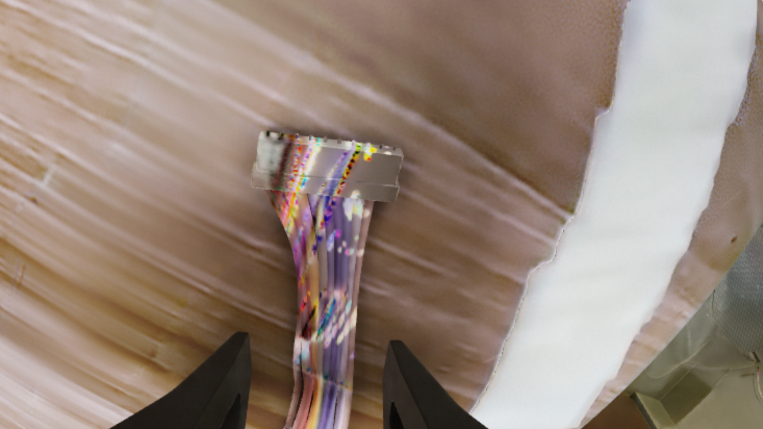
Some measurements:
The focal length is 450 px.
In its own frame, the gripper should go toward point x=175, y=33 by 1.1 in to the left and 2.9 in up.
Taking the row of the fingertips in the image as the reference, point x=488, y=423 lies below it.
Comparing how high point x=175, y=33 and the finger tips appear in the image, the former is higher.
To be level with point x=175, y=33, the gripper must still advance 0.4 in.
